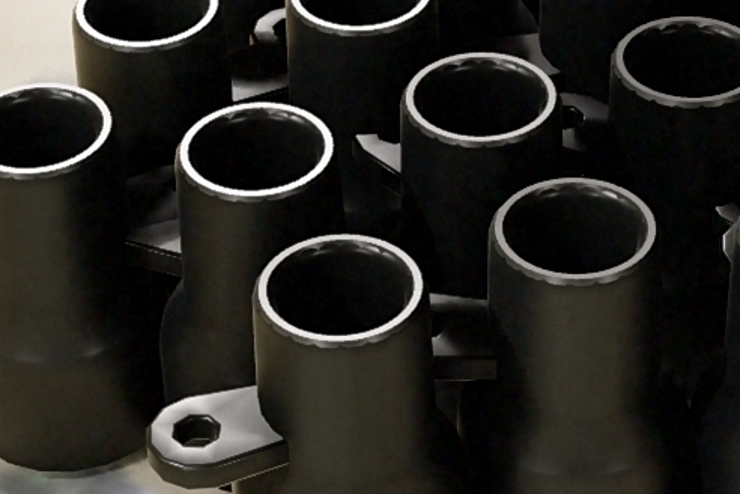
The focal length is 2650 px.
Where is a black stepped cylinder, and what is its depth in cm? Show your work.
Pixel: (590, 315)
Edges: (457, 403), (673, 368)
Apparent size = √((673 - 457)² + (403 - 368)²) = 219 px
True size ≈ 2.4 cm
Depth = focal length × true size / apparent size = 2650 × 2.4 / 219 = 29.0 cm
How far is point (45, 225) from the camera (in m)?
0.299
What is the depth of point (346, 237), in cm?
28.3
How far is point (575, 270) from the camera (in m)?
0.295
